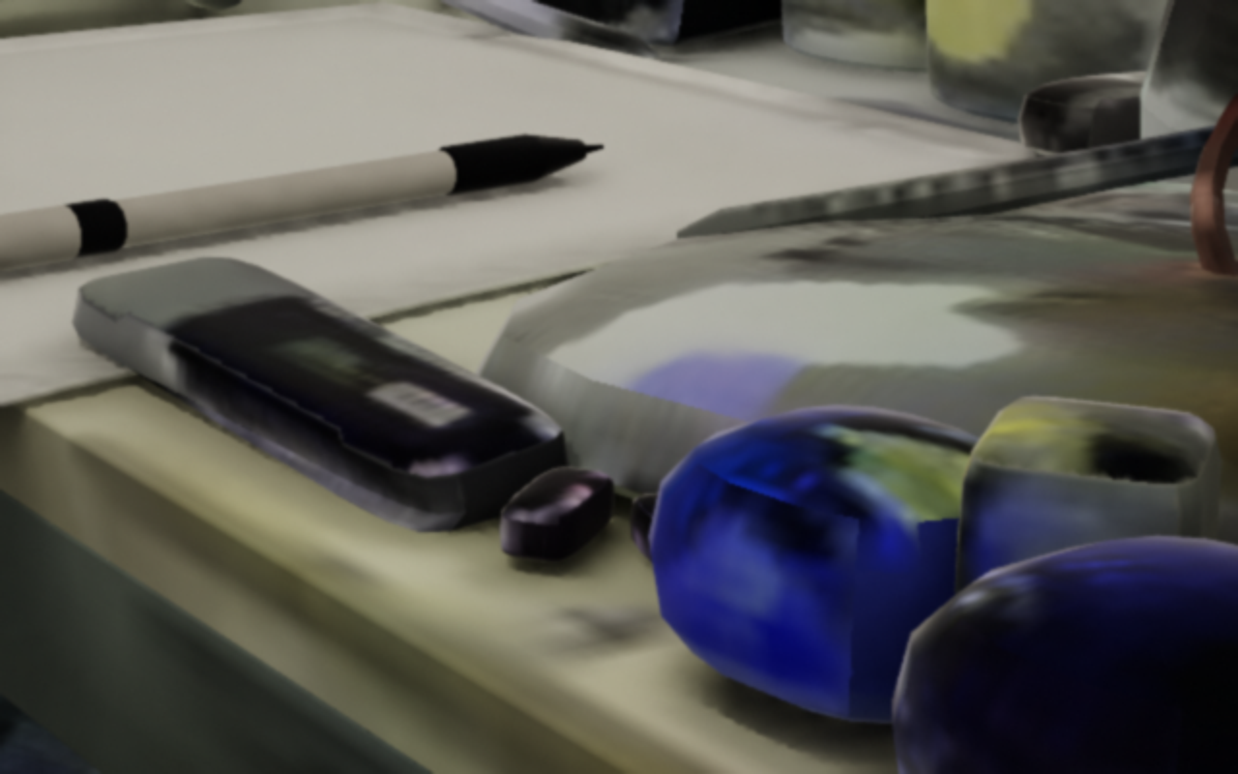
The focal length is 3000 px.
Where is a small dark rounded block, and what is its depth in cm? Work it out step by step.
Location: (552, 527)
Edge pixels: (528, 484), (586, 543)
Span in pixels = sqrt((586 - 528)**2 + (543 - 484)**2) = 83 px
Actual span ~ 1.1 cm
Distance = focal length * actual span / span in pixels = 3000 * 1.1 / 83 = 39.8 cm
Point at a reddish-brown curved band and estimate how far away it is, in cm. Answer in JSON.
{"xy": [1204, 190], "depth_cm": 44.0}
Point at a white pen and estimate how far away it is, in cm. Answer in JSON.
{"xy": [182, 211], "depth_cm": 55.0}
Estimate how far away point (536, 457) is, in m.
0.417
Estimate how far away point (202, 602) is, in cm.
42.1
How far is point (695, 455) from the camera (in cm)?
35.3
